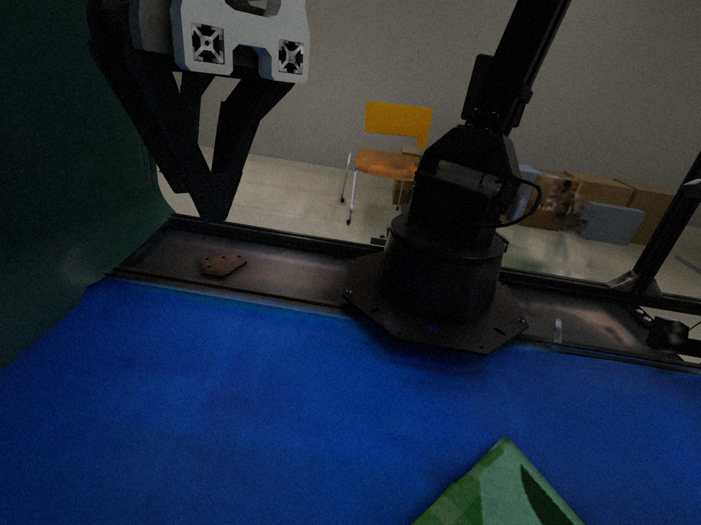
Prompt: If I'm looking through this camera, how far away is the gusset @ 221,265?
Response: 46.6 cm

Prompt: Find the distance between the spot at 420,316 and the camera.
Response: 37.1 cm

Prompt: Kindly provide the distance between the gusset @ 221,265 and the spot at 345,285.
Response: 17.2 cm

